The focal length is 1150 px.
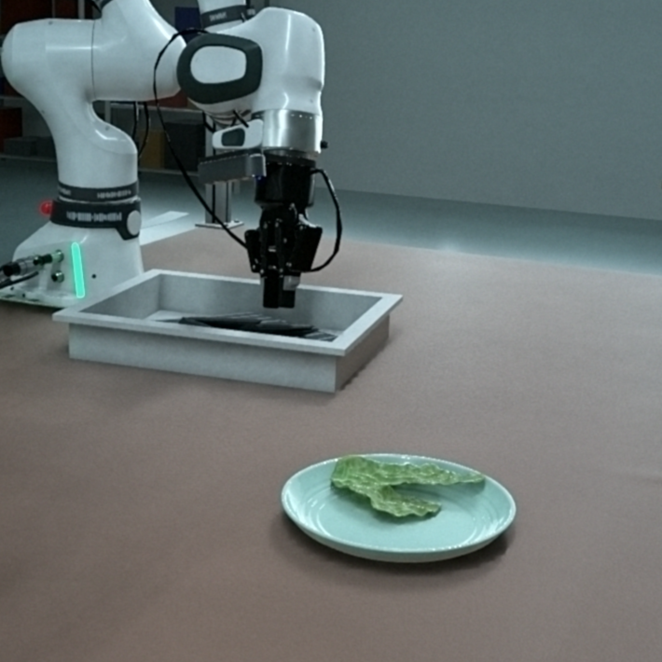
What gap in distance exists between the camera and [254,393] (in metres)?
1.323

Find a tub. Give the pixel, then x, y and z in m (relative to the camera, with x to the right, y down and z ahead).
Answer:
[95,321], at (-0.284, -0.012, 1.385)

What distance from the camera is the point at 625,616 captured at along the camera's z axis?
85.2 centimetres

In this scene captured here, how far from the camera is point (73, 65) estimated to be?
154.8 centimetres

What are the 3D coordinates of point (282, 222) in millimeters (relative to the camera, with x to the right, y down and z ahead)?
(-60, -132, 1393)

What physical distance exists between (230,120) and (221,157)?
12.8cm

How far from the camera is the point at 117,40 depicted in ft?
5.082

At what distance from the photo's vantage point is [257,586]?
88.2cm

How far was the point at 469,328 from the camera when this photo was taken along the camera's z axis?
1628mm

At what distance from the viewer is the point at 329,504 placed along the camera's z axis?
101.7cm

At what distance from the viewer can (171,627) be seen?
821mm

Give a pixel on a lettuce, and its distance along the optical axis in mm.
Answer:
[369, 479], 1040 mm

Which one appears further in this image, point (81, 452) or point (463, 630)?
point (81, 452)

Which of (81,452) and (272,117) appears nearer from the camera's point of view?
(81,452)

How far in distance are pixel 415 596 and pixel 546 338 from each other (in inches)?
30.54

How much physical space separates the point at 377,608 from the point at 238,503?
0.214 metres

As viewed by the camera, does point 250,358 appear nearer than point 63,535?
No

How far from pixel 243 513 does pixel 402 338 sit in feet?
1.973

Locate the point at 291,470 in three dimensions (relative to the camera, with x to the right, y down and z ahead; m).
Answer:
(-0.038, 0.134, 1.105)
